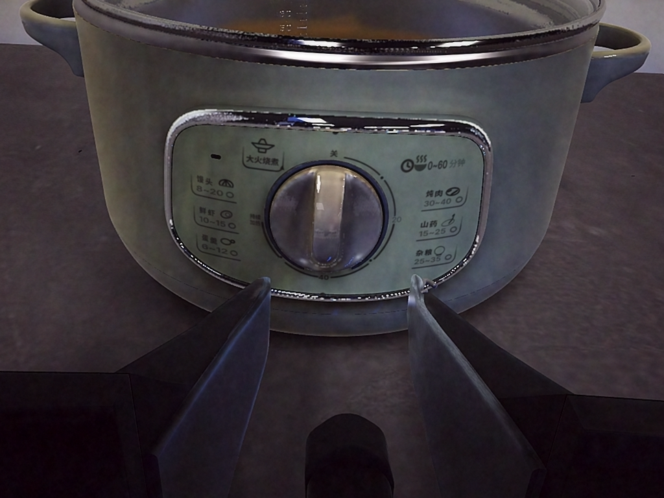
How far does the camera sit from the green electric pot at (384, 192)? In centimeters, please.
17

i need the depth for the spot at pixel (631, 355)
In centimeters, please.
25

So how far away from us is the spot at pixel (88, 355) in this picture? In centimeters, please.
23

